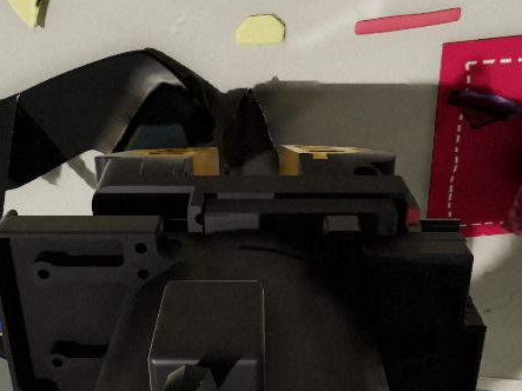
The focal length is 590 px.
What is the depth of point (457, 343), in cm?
12.9
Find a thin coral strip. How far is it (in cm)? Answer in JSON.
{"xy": [402, 22], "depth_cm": 18.6}
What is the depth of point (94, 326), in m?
0.127
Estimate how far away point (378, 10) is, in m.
0.186
